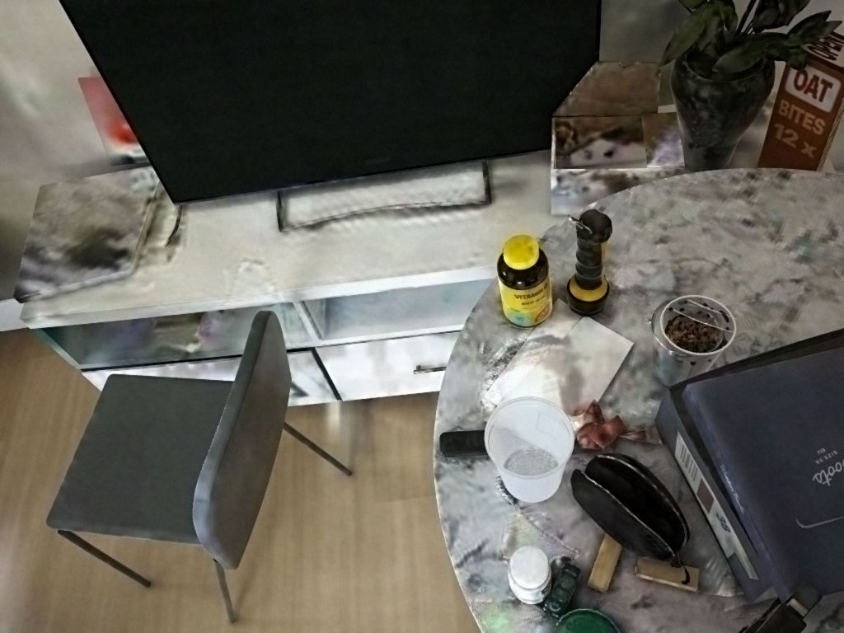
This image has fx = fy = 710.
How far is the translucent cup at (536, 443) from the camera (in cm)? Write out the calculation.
Actual span: about 11.3 cm
Endpoints: (496, 466), (571, 425)
Span in pixels = sqrt((571 - 496)^2 + (466 - 425)^2) = 85 px
Depth = focal length * actual span / span in pixels = 710 * 11.3 / 85 = 94.4 cm
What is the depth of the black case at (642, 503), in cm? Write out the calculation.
Actual span: about 9.7 cm
Endpoints: (610, 536), (662, 484)
Span in pixels = sqrt((662 - 610)^2 + (536 - 484)^2) = 74 px
Depth = focal length * actual span / span in pixels = 710 * 9.7 / 74 = 93.1 cm
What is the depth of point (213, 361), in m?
1.698
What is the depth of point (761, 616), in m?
0.790
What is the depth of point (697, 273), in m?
1.183
